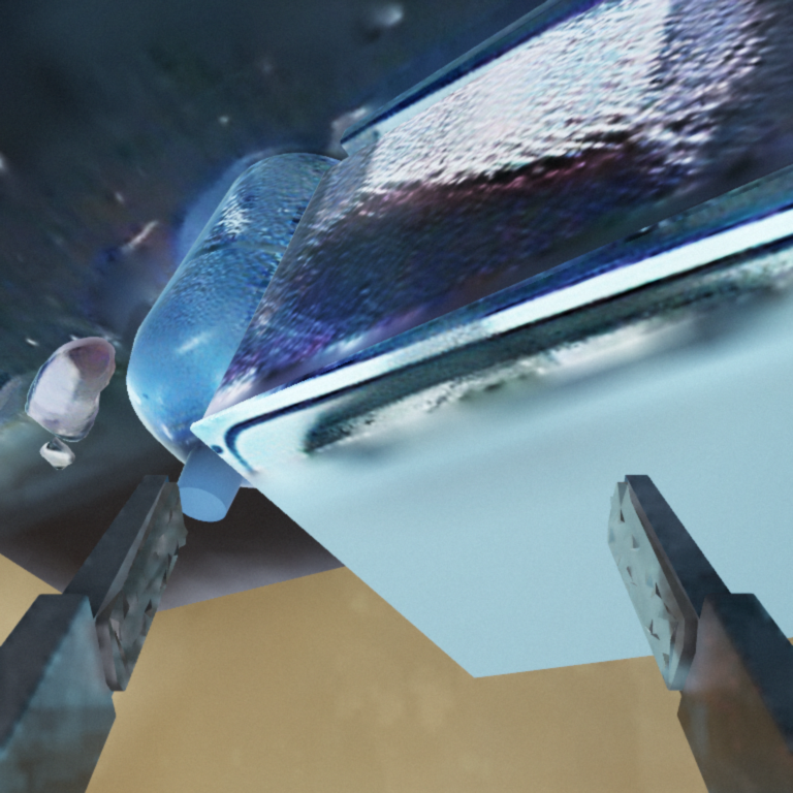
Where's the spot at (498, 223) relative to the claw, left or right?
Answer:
right
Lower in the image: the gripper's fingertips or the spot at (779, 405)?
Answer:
the gripper's fingertips
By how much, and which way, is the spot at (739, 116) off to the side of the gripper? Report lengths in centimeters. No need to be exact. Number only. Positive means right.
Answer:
+19
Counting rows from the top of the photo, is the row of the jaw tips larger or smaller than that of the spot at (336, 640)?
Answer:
smaller
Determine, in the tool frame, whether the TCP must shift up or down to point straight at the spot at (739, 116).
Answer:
up
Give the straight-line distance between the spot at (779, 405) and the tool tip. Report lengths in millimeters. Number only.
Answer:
369
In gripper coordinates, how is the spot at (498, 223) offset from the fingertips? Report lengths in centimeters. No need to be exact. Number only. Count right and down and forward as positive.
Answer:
(+7, +3, +37)
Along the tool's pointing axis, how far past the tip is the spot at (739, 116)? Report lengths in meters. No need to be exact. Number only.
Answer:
0.31
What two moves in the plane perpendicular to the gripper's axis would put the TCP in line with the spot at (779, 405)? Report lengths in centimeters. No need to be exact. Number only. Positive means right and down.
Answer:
(+23, +11)
